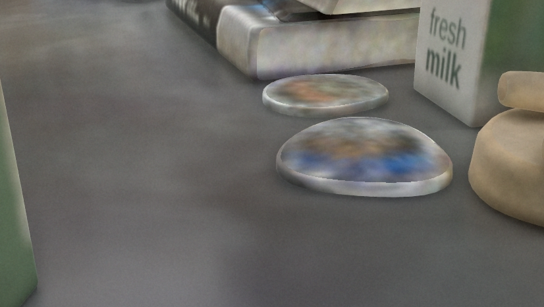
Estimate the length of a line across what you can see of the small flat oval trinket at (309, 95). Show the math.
Actual size ~ 5.4 cm
Opposite edges: (262, 95), (388, 95)
Apparent size = 388 - 262 = 126 px
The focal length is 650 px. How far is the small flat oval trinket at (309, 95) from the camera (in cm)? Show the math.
Depth = focal length * actual size / apparent size = 650 * 5.4 / 126 = 27.9 cm
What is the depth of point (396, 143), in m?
0.229
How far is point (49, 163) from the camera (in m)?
0.227
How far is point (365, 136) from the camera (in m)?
0.235
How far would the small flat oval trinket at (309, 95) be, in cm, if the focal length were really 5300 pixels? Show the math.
Depth = focal length * actual size / apparent size = 5300 * 5.4 / 126 = 227.1 cm
